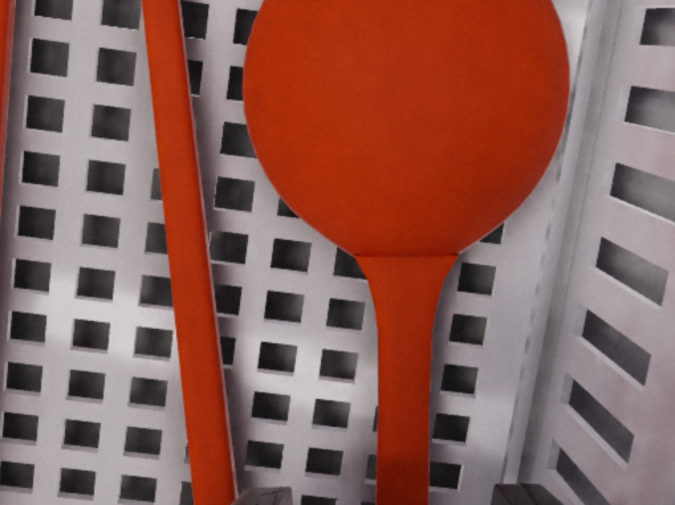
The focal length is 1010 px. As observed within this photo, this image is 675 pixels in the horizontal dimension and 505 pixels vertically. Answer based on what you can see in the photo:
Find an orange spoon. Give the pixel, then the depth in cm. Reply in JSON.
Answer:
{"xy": [387, 74], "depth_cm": 12.0}

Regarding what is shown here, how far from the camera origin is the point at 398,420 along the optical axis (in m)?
0.137

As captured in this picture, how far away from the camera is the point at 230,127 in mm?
140

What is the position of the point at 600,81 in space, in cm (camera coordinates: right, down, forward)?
(3.6, -2.3, 13.7)

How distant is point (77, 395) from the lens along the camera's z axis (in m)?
0.149

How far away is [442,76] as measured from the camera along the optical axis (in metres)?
0.120

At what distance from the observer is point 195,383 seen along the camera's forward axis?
13.4 centimetres

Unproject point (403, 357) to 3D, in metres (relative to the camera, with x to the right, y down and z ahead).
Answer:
(0.009, 0.014, 0.135)

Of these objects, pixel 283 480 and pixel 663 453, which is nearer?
pixel 663 453

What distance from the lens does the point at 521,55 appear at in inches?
4.84

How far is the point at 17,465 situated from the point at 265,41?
74mm

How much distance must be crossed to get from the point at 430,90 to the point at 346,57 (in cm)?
1.1

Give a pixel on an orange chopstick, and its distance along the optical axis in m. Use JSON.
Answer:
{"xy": [177, 88], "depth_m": 0.126}

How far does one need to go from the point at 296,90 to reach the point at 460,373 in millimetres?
51

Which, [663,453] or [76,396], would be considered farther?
[76,396]

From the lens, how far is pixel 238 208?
14.3 cm

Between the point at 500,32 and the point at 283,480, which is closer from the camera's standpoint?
the point at 500,32

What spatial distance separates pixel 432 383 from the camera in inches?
5.57
